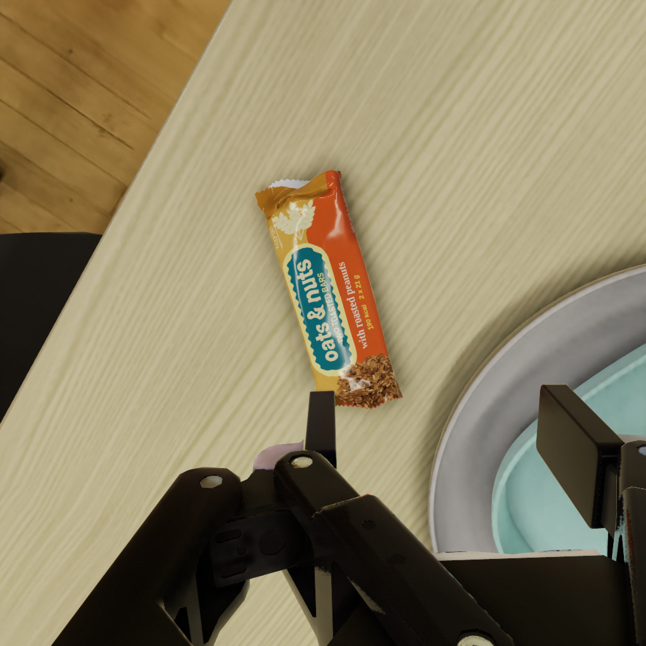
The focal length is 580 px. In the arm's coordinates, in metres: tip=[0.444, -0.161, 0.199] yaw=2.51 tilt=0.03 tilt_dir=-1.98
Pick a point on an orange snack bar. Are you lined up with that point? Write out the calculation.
Orange snack bar: at (340, 274)
Going straight down, the gripper lands at: (389, 307)
Offset right in the image ≈ -0.025 m
Offset up in the image ≈ 0.022 m
Image right, in the arm's axes = (cos(yaw), sin(yaw)) = (cos(2.51), sin(2.51)) = (-0.807, 0.590)
Image up, in the arm's axes = (-sin(yaw), cos(yaw)) = (-0.590, -0.807)
Move = offset right * image right + offset up * image up = -0.025 * (-0.807, 0.590) + 0.022 * (-0.590, -0.807) = (0.007, -0.033) m
Target = tip + move = (0.444, -0.161) + (0.007, -0.033) = (0.451, -0.194) m
Distance to move = sqrt(0.007^2 + (-0.033)^2) = 0.034 m
Lined up (within 0.02 m)? 0.034 >= 0.02, so no
